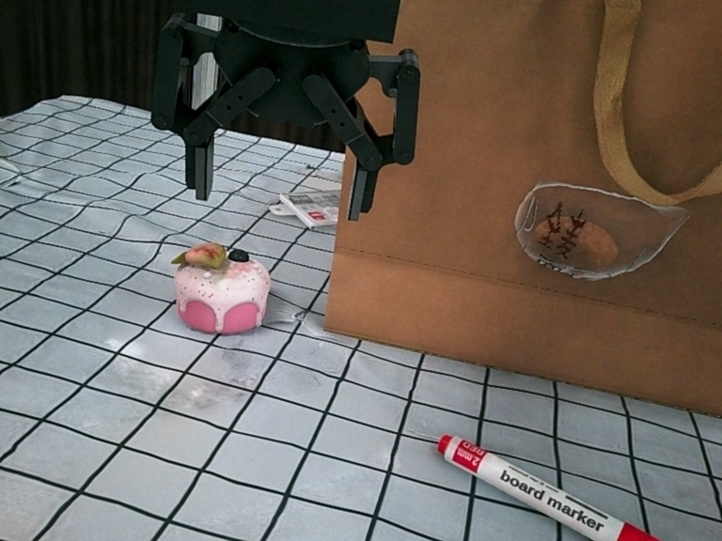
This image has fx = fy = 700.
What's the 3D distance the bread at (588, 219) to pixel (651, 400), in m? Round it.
0.15 metres.

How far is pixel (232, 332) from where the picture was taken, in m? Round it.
0.50 metres.

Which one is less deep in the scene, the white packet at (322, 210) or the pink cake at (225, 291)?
The pink cake.

